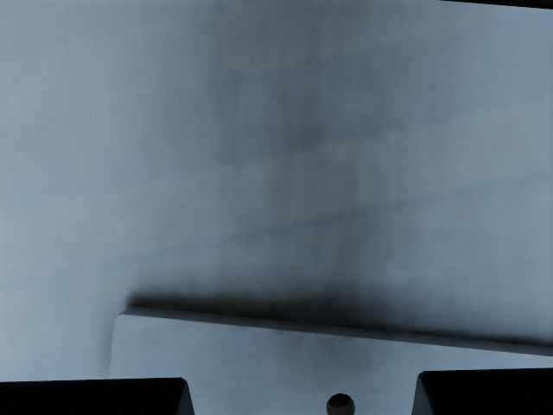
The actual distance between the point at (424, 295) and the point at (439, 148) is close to 5 cm.
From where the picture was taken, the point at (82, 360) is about 21 cm away.
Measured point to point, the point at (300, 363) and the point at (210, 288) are 4 cm apart.
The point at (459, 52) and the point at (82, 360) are 16 cm apart.
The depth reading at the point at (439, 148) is 21 cm.
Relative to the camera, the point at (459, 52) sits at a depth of 21 cm.
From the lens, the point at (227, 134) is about 21 cm away.
